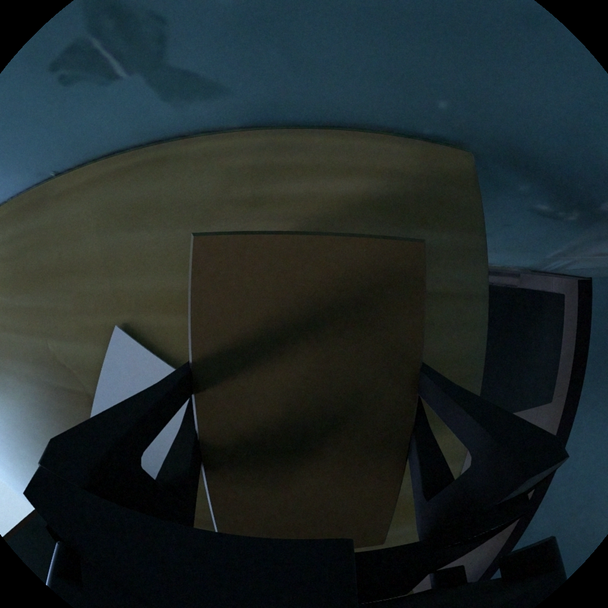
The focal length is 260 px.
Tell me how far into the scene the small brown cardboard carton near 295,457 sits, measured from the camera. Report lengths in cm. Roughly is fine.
9 centimetres
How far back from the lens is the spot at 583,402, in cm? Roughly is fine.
82 centimetres
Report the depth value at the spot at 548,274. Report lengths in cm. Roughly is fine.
83 centimetres
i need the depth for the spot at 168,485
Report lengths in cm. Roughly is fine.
7 centimetres
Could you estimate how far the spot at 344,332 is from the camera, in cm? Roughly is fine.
9 centimetres
